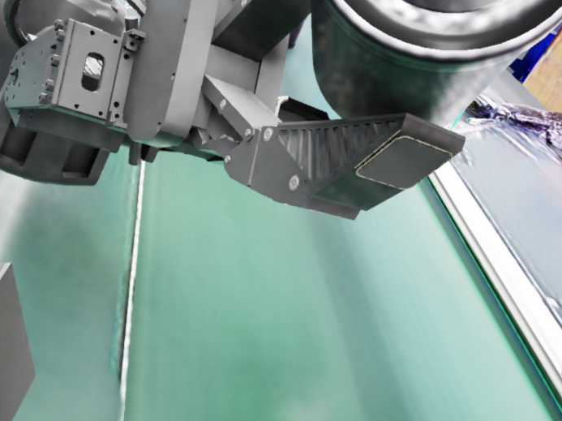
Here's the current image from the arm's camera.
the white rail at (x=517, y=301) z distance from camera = 69.5 cm.
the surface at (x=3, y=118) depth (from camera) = 39.6 cm.
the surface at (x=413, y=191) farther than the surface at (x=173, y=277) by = 34.4 cm.
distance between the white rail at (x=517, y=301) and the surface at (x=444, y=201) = 18.6 cm.
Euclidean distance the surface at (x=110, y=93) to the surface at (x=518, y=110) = 122.5 cm.
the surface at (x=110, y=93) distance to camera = 32.0 cm.
